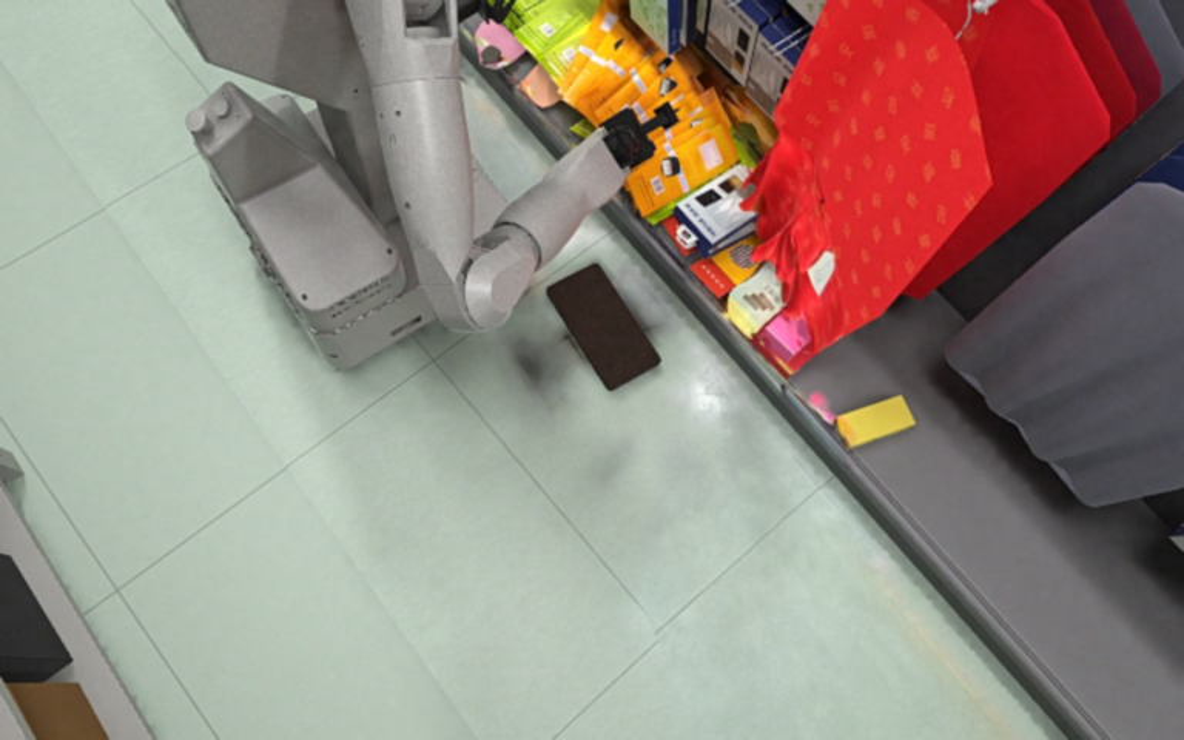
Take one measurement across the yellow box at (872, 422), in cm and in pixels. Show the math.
Real size ≈ 16.7 cm
Endpoints: (837, 434), (909, 410)
Apparent size = √((909 − 837)² + (434 − 410)²) = 76 px
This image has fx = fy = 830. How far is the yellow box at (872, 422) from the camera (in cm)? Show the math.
Depth = focal length × real size / apparent size = 830 × 16.7 / 76 = 182.4 cm
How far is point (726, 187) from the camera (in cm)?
189.4
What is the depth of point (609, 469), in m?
1.881
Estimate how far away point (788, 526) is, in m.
1.872
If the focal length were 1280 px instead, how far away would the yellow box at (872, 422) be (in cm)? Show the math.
Depth = focal length × real size / apparent size = 1280 × 16.7 / 76 = 281.3 cm
